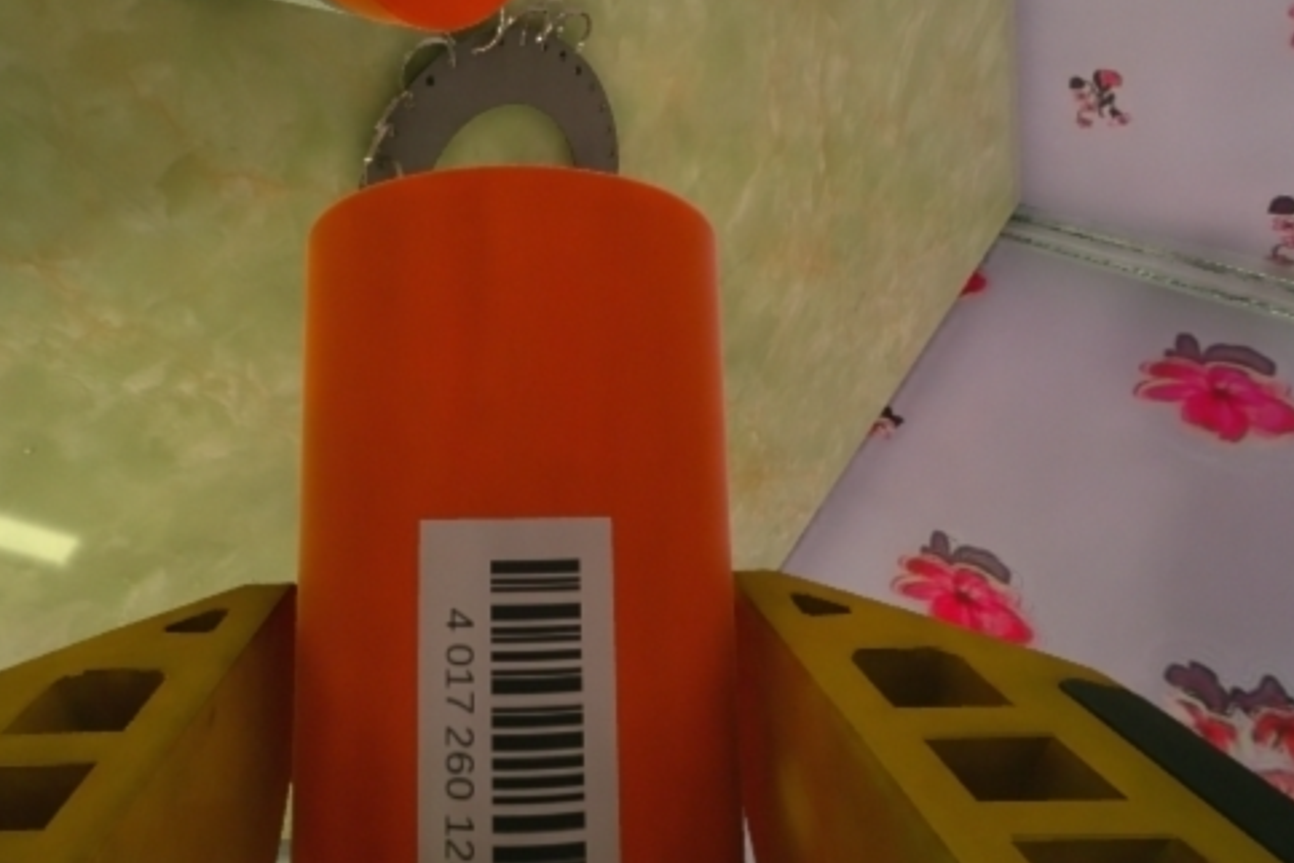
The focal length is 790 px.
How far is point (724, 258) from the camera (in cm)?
46.2
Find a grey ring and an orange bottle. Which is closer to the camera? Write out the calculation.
Grey ring: at (483, 79), depth ≈ 29.2 cm
Orange bottle: at (555, 639), depth ≈ 6.7 cm
Comparison: 6.7 < 29.2
Answer: orange bottle
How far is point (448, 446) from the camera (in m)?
0.070
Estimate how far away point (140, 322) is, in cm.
25.0
